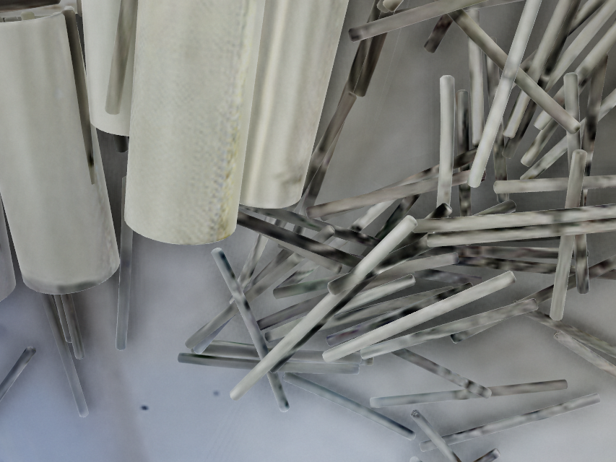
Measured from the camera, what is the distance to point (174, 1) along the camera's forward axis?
11.2 centimetres

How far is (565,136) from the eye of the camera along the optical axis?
0.15 meters

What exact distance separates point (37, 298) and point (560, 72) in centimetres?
13.7

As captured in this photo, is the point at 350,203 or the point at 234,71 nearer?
the point at 234,71

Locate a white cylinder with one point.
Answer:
[52,199]

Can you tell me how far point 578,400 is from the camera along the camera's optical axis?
7.10 inches

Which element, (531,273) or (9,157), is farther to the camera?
(531,273)

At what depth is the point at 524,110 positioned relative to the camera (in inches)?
5.72

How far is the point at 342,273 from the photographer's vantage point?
17.1cm

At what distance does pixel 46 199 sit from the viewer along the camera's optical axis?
14.2cm

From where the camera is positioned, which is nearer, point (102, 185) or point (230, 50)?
point (230, 50)

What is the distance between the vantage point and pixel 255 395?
18.8 centimetres

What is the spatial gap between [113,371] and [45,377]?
0.02 metres

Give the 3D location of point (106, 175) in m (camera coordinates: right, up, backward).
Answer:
(-0.045, 0.012, -0.164)

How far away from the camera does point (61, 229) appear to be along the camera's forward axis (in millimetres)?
146

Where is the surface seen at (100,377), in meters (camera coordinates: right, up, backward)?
(-0.056, -0.040, -0.199)

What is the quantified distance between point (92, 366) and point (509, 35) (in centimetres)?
13.5

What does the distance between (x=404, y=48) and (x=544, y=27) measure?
28mm
